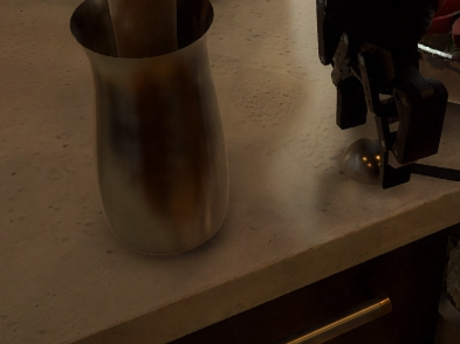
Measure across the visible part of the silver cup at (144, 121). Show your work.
Actual size ≈ 7.7 cm
Edge pixels: (91, 126), (221, 114)
Size in the image = √((221 - 91)² + (126 - 114)²) = 131 px
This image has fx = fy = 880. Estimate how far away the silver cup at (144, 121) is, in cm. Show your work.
Distance from the camera = focal length · actual size / size in the image = 880 · 7.7 / 131 = 51.7 cm
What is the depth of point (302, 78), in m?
0.72
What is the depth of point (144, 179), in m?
0.52
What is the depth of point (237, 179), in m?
0.63
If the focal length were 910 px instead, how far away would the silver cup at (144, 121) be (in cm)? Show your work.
Distance from the camera = focal length · actual size / size in the image = 910 · 7.7 / 131 = 53.5 cm
